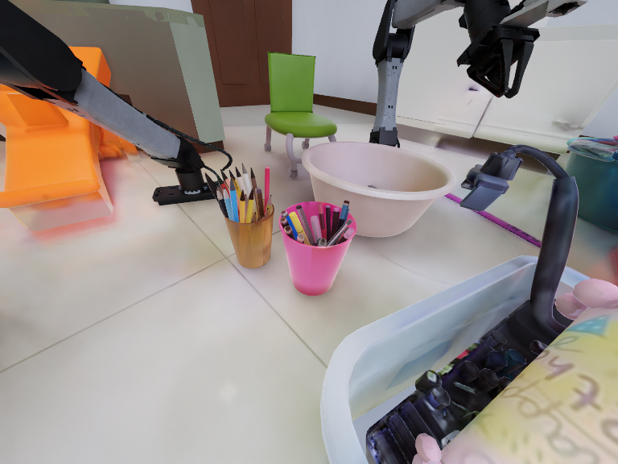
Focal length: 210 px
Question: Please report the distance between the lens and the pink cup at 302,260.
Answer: 294 millimeters.

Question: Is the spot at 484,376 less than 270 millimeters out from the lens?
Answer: Yes.

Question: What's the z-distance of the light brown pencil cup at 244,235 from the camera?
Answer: 340 millimeters.

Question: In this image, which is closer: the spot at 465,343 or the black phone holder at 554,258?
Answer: The black phone holder at 554,258.

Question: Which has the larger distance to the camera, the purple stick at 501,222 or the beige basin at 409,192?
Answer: The purple stick.

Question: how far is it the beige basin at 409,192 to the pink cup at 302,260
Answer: 236 millimeters.

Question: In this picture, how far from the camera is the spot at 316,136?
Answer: 689 millimeters.

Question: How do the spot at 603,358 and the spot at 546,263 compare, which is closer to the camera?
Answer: The spot at 603,358.

